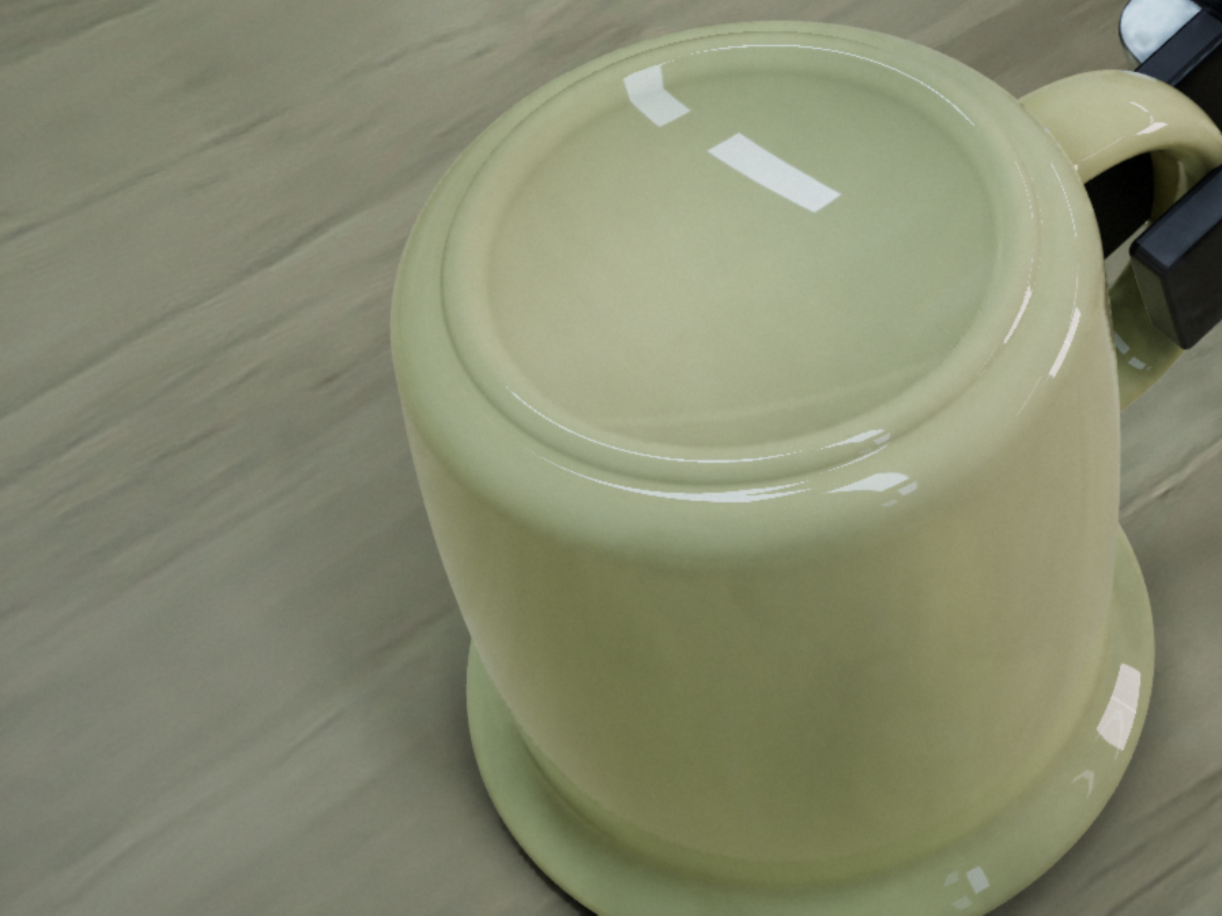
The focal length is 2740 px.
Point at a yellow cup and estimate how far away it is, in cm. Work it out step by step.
Position in the image: (784, 690)
Endpoints: (405, 424), (1122, 528)
Span in the image = sqrt((1122 - 405)^2 + (528 - 424)^2) = 725 px
Actual span ≈ 8.8 cm
Distance = focal length * actual span / span in the image = 2740 * 8.8 / 725 = 33.3 cm
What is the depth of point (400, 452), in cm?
42.0
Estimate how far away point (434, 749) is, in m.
0.380
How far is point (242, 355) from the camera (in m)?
0.434
